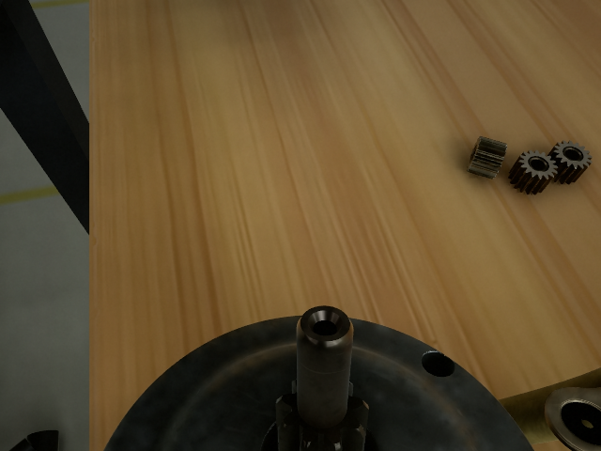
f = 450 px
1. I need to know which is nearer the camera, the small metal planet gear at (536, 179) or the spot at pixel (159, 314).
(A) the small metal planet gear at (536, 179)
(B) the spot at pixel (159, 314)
B
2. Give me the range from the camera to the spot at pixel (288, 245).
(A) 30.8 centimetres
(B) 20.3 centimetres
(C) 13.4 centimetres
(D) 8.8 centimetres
B
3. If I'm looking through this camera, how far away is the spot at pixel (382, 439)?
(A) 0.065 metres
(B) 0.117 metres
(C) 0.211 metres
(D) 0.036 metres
A
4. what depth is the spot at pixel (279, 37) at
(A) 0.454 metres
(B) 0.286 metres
B
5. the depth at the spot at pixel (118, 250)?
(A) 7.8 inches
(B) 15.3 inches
A
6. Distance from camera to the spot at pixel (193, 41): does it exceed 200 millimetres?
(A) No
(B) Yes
B
